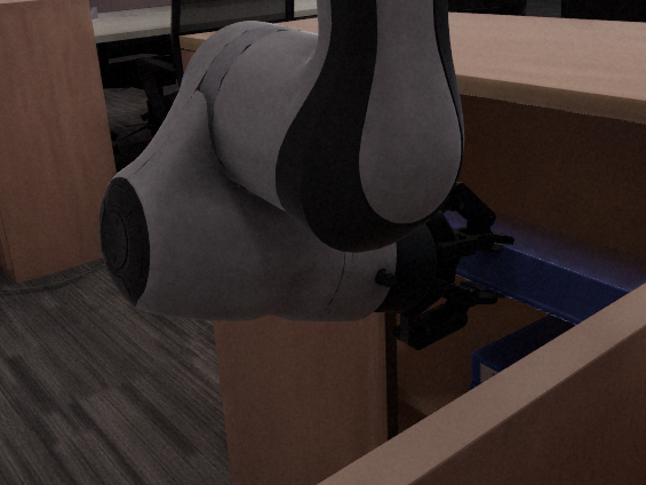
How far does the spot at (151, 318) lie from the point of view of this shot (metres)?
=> I'd say 2.178 metres.
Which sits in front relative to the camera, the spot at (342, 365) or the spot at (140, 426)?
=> Going with the spot at (342, 365).
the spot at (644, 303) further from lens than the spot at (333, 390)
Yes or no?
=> no
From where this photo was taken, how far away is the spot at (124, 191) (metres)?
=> Its depth is about 0.392 metres.
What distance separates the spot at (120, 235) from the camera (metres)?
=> About 0.399 metres from the camera.
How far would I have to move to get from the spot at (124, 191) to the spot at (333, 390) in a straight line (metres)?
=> approx 0.676 metres
